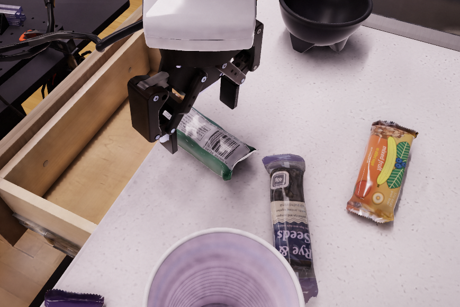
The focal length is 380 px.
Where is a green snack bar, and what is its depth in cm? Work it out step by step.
Location: (216, 148)
Opposite edges: (202, 163), (224, 129)
Size in pixels = √((224 - 202)² + (163 - 129)²) = 40 px
Physical size ≈ 4.4 cm
Depth = focal length × physical size / size in pixels = 380 × 4.4 / 40 = 41.8 cm
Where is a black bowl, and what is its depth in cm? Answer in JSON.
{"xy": [333, 14], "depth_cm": 55.0}
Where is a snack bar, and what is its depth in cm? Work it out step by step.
Location: (280, 174)
Opposite edges: (272, 232), (308, 227)
Size in pixels = √((308 - 272)² + (232 - 227)²) = 36 px
Physical size ≈ 3.4 cm
Depth = focal length × physical size / size in pixels = 380 × 3.4 / 36 = 35.9 cm
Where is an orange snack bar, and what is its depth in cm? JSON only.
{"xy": [370, 185], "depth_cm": 37.3}
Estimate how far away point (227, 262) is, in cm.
26.6
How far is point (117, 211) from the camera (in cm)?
38.0
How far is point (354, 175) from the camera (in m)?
0.408
